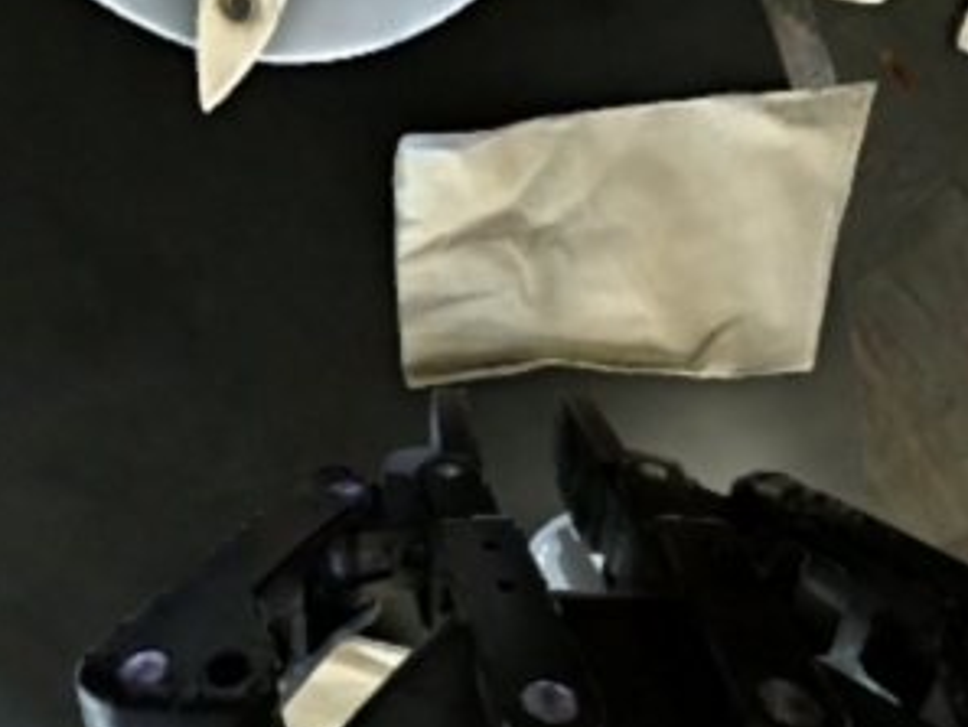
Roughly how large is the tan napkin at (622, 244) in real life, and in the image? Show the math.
Physical size: about 16.3 cm
Endpoints: (395, 265), (837, 226)
Size in pixels = sqrt((837 - 395)^2 + (265 - 226)^2) = 444 px
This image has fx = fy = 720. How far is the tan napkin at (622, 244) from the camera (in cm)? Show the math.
Depth = focal length * physical size / size in pixels = 720 * 16.3 / 444 = 26.4 cm
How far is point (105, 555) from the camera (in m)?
0.327
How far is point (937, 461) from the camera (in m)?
1.269
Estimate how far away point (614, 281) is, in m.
0.270
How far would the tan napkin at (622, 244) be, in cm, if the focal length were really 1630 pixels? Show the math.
Depth = focal length * physical size / size in pixels = 1630 * 16.3 / 444 = 59.8 cm
